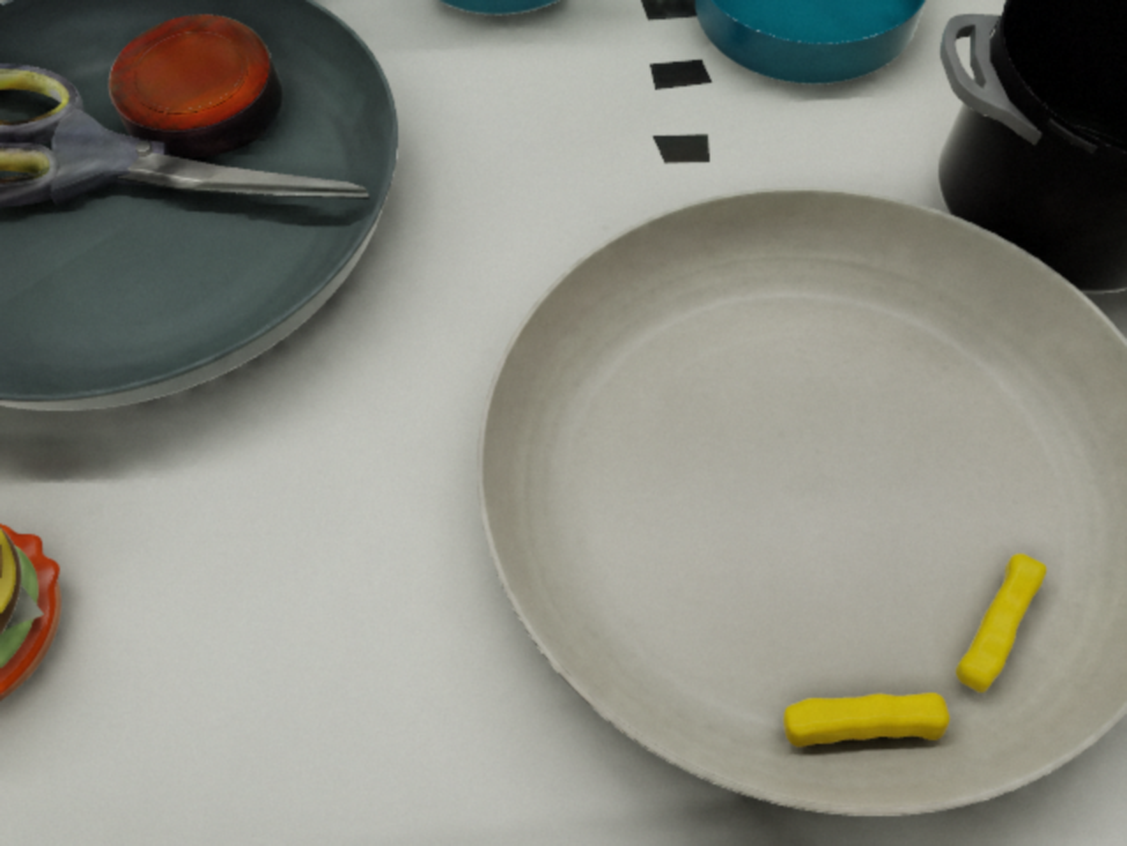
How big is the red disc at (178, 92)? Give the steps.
Actual span ≈ 7.4 cm
Edges: (118, 113), (272, 61)
Apparent span = √((272 − 118)² + (113 − 61)²) = 163 px
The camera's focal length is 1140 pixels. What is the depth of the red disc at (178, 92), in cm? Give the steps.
Distance from the camera = focal length × actual span ÷ apparent span = 1140 × 7.4 ÷ 163 = 51.8 cm
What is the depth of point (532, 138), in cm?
53.9
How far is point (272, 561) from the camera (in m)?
0.428
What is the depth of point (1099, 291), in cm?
46.6
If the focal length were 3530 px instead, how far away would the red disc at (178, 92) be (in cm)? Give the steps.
Distance from the camera = focal length × actual span ÷ apparent span = 3530 × 7.4 ÷ 163 = 160.3 cm
